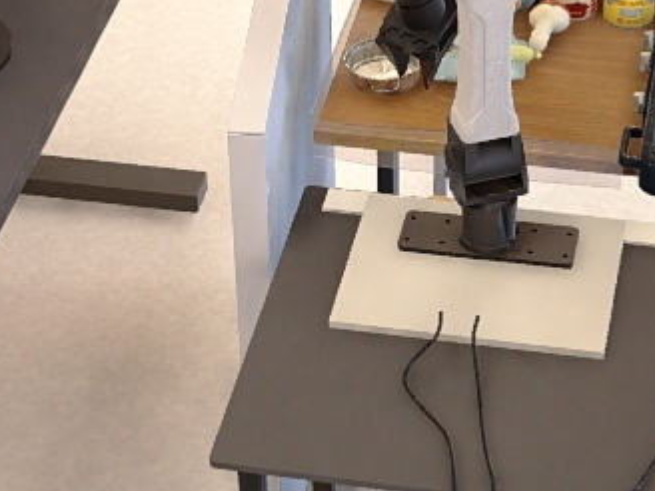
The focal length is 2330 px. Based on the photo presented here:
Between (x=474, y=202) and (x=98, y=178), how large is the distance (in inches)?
54.71

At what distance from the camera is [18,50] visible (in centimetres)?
290.4

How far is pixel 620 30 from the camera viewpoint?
3.002 meters

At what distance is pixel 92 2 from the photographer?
9.807 ft

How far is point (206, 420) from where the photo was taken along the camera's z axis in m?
3.442

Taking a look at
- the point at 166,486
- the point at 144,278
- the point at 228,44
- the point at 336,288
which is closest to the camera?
the point at 336,288

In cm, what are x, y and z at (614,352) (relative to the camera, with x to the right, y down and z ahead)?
(30.8, 11.5, 251.3)

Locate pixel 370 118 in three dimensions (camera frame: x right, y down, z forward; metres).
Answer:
(0.053, -0.155, 2.858)

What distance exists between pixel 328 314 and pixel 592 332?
0.289m

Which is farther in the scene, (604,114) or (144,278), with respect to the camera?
(144,278)

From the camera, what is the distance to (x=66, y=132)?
4033 millimetres

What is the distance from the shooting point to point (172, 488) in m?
3.330

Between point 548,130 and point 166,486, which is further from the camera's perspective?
point 166,486

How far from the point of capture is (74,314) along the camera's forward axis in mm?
3642

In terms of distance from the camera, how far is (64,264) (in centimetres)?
374.2

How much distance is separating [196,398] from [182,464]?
0.469 feet

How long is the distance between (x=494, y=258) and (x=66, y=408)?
1050mm

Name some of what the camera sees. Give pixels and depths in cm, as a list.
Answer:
- mushroom (548, 10): 296.8 cm
